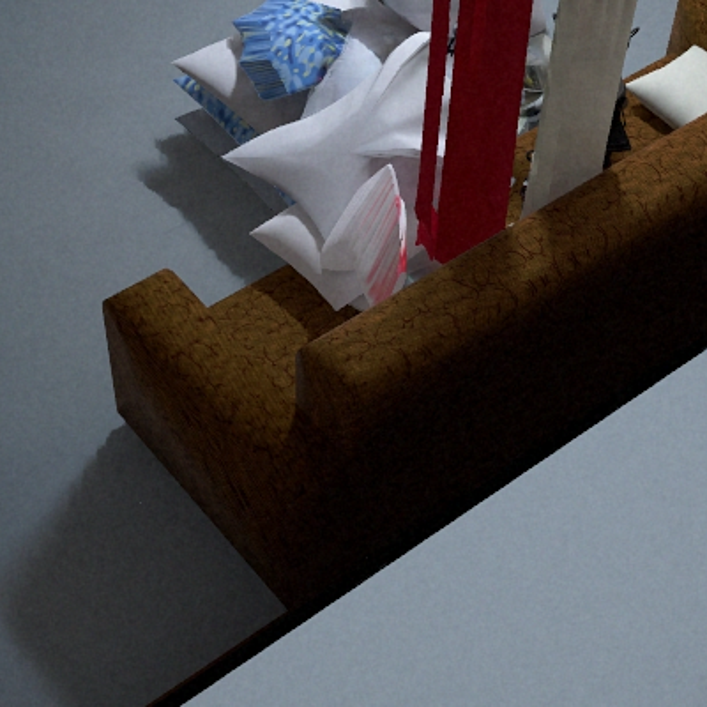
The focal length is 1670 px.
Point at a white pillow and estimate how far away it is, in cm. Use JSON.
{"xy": [354, 237], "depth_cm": 413.4}
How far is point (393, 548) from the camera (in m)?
4.167
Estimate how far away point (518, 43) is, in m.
3.628
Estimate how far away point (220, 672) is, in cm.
394.6
